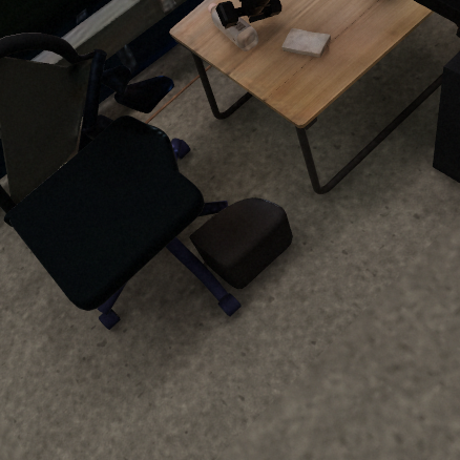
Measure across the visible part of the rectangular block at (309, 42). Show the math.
Physical size ≈ 11.8 cm
Endpoints: (285, 38), (326, 46)
Size in the image = sqrt((326 - 285)^2 + (46 - 38)^2) = 42 px
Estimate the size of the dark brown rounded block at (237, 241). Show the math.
Physical size ≈ 28.5 cm
Endpoints: (210, 267), (278, 205)
Size in the image = sqrt((278 - 210)^2 + (267 - 205)^2) = 92 px
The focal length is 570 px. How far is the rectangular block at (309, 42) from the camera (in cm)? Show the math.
Distance = focal length * physical size / size in the image = 570 * 11.8 / 42 = 160.1 cm
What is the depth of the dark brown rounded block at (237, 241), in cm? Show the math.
Distance = focal length * physical size / size in the image = 570 * 28.5 / 92 = 176.6 cm
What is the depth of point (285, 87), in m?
1.529
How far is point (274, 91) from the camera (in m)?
1.533
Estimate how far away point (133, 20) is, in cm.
196.4
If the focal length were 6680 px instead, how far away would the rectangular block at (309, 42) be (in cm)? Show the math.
Distance = focal length * physical size / size in the image = 6680 * 11.8 / 42 = 1876.8 cm
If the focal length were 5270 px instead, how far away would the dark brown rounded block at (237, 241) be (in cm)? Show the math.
Distance = focal length * physical size / size in the image = 5270 * 28.5 / 92 = 1632.6 cm
